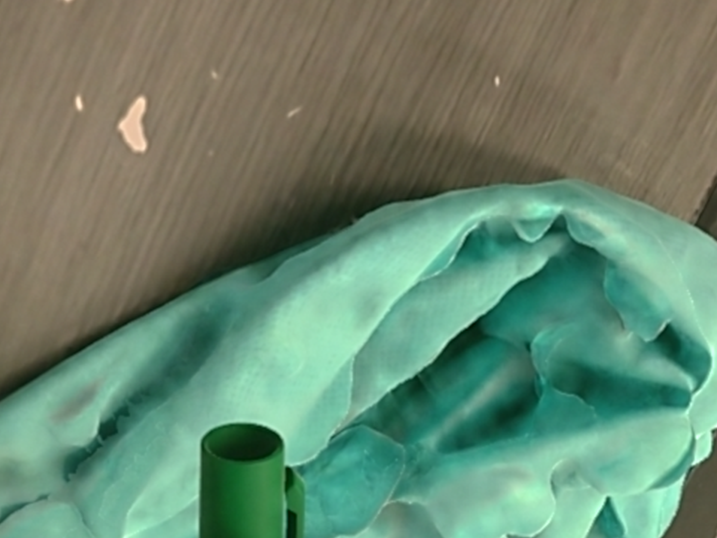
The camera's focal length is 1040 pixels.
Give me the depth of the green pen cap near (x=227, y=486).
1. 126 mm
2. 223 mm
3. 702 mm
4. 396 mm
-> 1
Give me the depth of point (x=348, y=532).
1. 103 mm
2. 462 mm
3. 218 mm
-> 3
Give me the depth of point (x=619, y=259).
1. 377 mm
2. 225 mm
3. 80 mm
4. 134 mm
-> 2
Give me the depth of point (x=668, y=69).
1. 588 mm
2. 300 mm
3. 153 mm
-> 2
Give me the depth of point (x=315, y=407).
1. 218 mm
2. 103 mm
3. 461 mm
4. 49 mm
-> 1
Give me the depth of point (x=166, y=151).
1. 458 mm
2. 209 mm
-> 2
